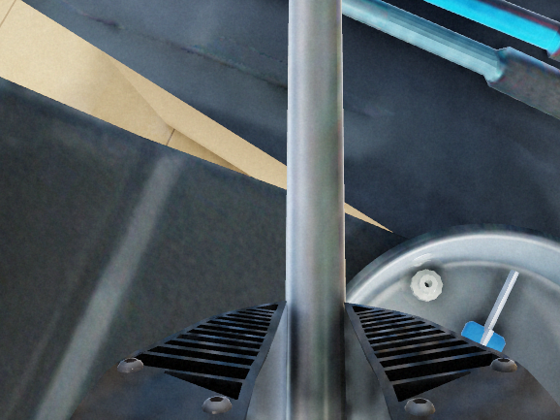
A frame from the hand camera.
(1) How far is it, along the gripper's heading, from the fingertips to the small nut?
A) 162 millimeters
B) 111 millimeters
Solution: A
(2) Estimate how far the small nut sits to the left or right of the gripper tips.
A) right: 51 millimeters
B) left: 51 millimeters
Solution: A
